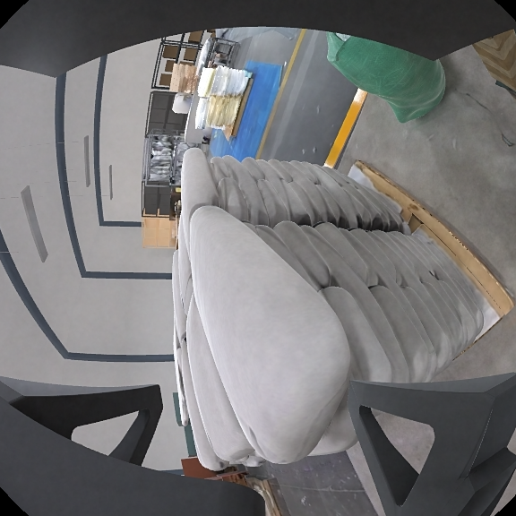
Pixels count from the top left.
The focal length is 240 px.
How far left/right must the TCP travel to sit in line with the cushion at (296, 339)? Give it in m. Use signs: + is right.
0.026
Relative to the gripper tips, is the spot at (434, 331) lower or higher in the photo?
higher
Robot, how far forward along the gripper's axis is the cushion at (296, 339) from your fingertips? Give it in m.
0.048
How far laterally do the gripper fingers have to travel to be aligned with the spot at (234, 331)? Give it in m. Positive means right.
-0.019
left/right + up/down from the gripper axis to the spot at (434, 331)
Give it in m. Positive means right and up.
(0.339, -0.068)
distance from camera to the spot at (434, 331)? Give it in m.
0.364
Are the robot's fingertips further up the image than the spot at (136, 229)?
no
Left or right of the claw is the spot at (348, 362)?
right
